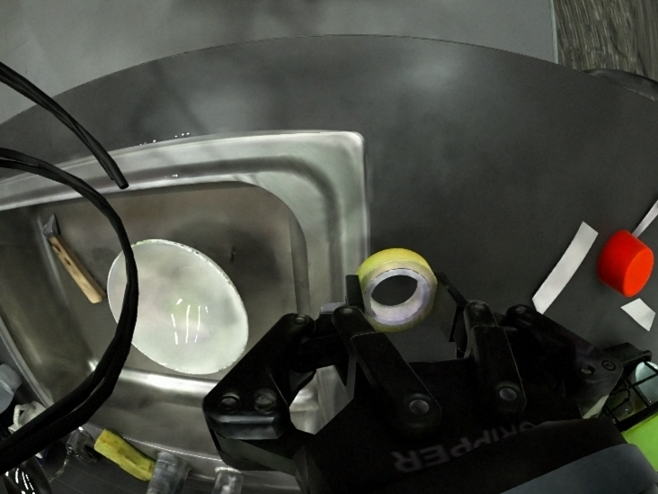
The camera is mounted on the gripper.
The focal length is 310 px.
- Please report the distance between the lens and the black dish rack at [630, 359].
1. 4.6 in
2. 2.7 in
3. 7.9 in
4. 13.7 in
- 3
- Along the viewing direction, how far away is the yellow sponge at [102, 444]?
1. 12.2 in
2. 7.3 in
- 1
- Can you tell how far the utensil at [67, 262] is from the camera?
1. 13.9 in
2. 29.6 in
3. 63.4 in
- 1
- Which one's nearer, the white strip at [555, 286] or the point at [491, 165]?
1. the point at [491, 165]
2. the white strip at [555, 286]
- 1
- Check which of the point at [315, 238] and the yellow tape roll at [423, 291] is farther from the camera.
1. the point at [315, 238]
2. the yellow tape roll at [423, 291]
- 1
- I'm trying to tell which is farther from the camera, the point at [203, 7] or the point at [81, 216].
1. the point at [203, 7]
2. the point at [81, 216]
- 1
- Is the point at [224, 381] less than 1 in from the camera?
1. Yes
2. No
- 2
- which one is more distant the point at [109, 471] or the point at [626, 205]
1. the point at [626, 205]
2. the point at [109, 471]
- 2
